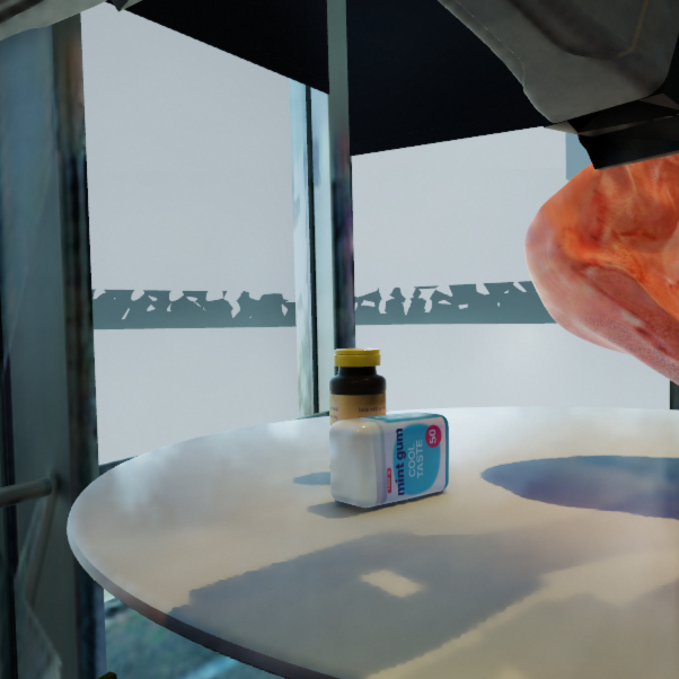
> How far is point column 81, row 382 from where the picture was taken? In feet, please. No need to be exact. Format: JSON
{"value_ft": 4}
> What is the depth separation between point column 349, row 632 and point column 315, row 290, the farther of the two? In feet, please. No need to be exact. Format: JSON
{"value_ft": 6}
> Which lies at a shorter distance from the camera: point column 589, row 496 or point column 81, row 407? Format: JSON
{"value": "point column 589, row 496"}
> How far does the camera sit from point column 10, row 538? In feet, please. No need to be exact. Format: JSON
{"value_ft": 4}
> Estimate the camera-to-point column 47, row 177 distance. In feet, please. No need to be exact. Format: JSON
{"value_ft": 4}
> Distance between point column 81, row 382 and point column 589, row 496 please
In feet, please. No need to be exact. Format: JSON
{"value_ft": 3}
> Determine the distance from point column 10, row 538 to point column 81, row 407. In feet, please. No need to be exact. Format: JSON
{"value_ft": 1}
